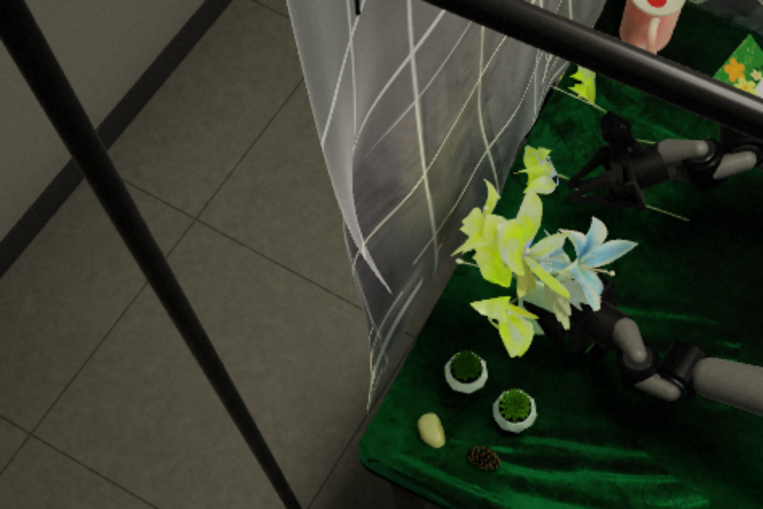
Input: Compute the depth of the blue lily at (586, 255) in camera coordinates.
1: 0.97 metres
2: 1.43 metres
Output: 2
Input: the potted succulent at (461, 379), width
1: 0.06 metres
2: 0.10 metres
Output: 1
